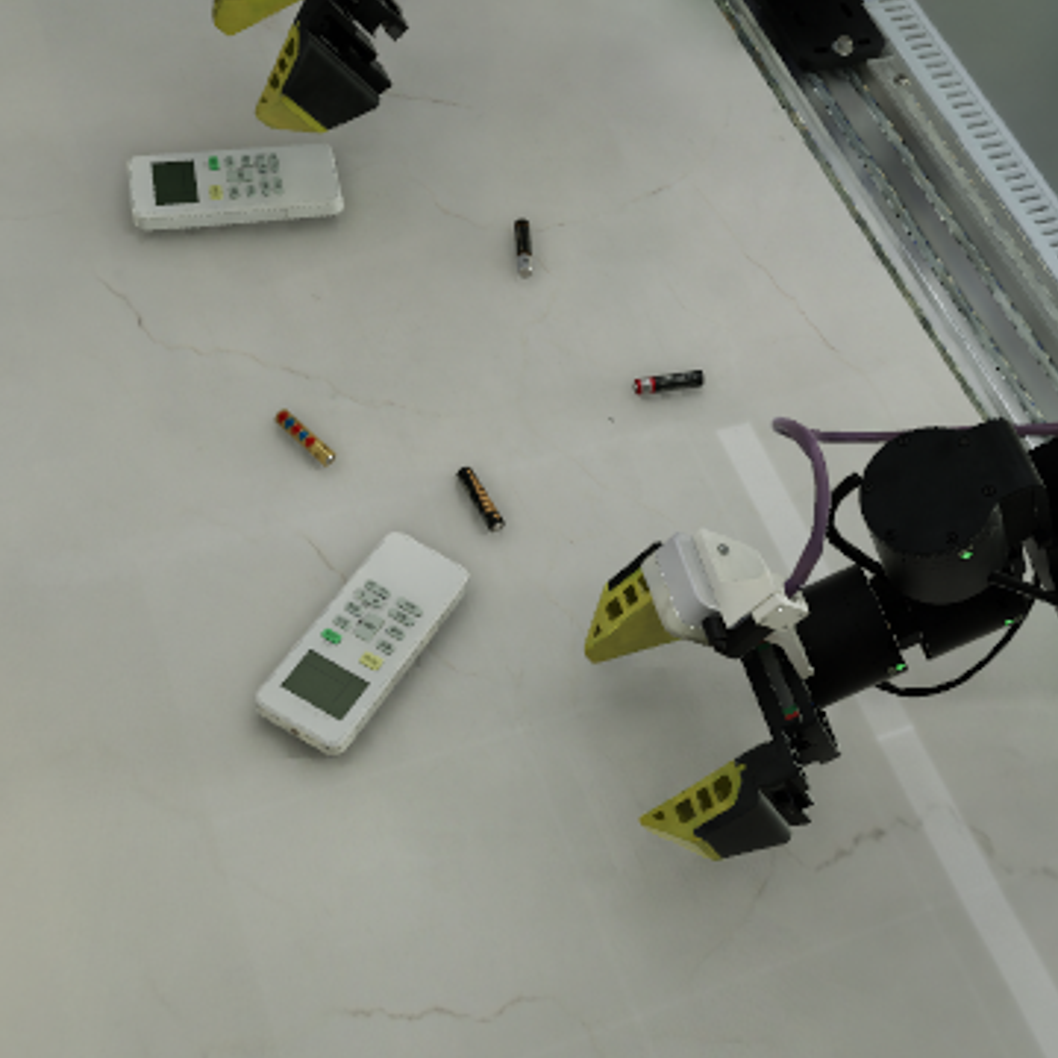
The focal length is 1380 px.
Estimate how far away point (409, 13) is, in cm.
100.3
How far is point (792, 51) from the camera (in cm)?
101.9
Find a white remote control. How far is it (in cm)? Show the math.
Pixel: (233, 195)
Opposite edges: (129, 194), (337, 177)
Size in pixels = sqrt((337 - 129)^2 + (194 - 177)^2) = 209 px
True size ≈ 13.0 cm
Distance from the camera = focal length * true size / size in pixels = 1380 * 13.0 / 209 = 85.8 cm
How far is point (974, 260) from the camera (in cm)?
95.2
